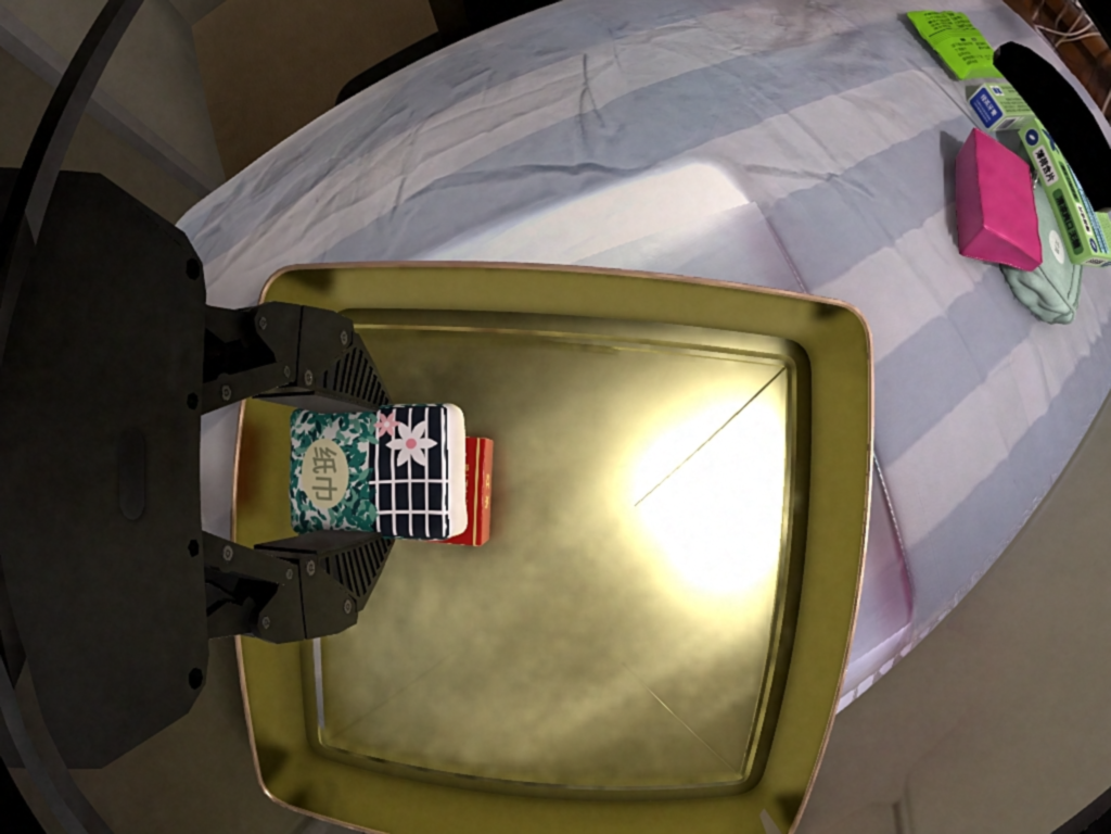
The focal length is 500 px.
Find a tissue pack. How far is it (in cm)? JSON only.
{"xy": [331, 478], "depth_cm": 18.3}
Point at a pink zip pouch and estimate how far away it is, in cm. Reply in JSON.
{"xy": [981, 220], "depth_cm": 23.0}
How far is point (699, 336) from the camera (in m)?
0.27
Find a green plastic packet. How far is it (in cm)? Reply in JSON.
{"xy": [972, 48], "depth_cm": 25.9}
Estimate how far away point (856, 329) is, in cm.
20.6
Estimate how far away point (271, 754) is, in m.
0.21
